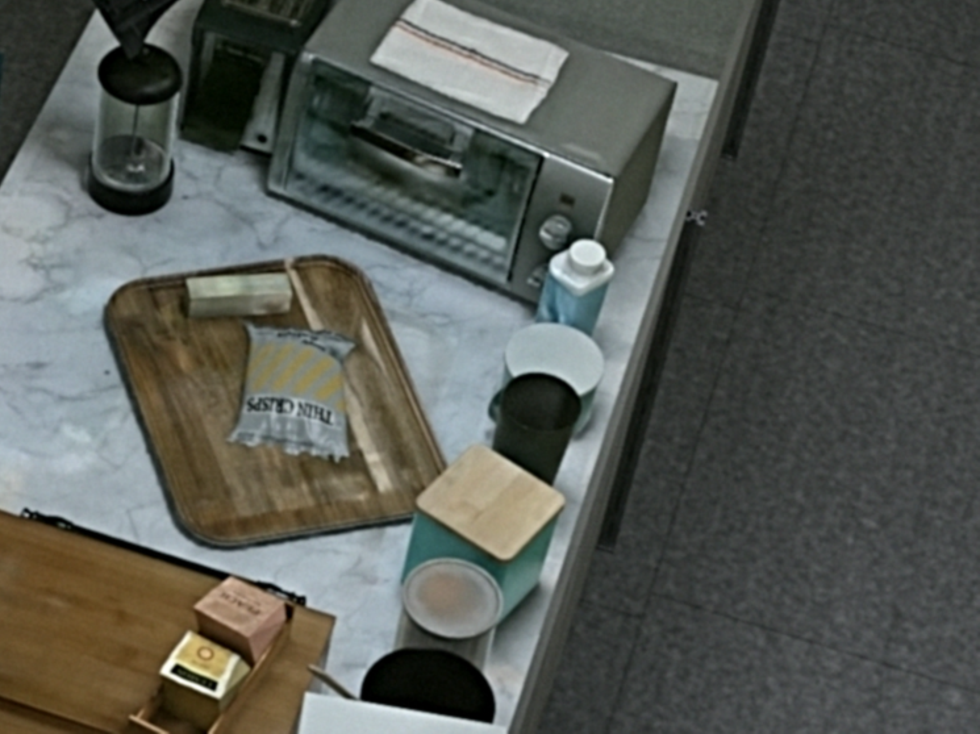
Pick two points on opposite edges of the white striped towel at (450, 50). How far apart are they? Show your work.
True size ~ 19.8 cm
Endpoints: (390, 26), (548, 90)
Size in the image = sqrt((548 - 390)**2 + (90 - 26)**2) = 170 px
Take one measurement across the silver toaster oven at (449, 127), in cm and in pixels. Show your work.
True size ~ 44.5 cm
Endpoints: (293, 64), (642, 207)
Size in the image = sqrt((642 - 293)**2 + (207 - 64)**2) = 377 px
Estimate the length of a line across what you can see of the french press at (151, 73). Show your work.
True size ~ 9.7 cm
Endpoints: (97, 73), (182, 73)
Size in the image = 182 - 97 = 85 px
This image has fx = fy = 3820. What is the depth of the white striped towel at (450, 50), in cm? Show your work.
Distance from the camera = focal length * true size / size in the image = 3820 * 19.8 / 170 = 444.9 cm
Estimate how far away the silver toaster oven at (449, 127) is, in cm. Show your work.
Distance from the camera = focal length * true size / size in the image = 3820 * 44.5 / 377 = 450.9 cm
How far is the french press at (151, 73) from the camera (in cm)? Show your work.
Distance from the camera = focal length * true size / size in the image = 3820 * 9.7 / 85 = 435.9 cm
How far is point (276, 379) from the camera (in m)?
4.252
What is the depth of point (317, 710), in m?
3.637
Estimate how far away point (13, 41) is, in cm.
566.3
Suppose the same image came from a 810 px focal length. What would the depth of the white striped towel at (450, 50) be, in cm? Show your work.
Distance from the camera = focal length * true size / size in the image = 810 * 19.8 / 170 = 94.3 cm
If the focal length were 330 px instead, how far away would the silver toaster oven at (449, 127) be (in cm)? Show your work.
Distance from the camera = focal length * true size / size in the image = 330 * 44.5 / 377 = 39.0 cm
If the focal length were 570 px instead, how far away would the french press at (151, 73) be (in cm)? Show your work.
Distance from the camera = focal length * true size / size in the image = 570 * 9.7 / 85 = 65.0 cm
